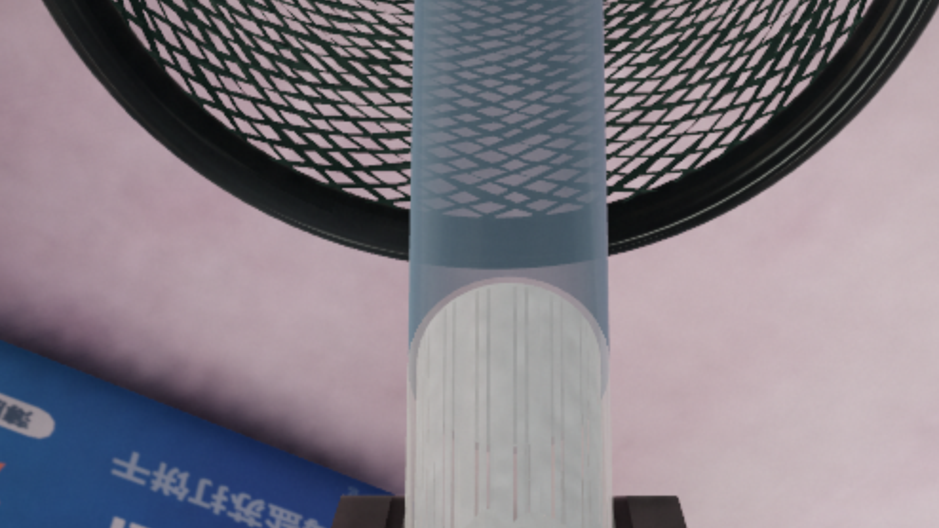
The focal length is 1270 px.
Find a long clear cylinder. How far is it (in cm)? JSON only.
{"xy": [542, 449], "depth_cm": 11.4}
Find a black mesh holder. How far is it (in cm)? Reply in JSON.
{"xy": [147, 78], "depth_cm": 12.7}
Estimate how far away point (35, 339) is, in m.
0.276
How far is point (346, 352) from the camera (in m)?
0.279
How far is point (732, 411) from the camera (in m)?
0.291
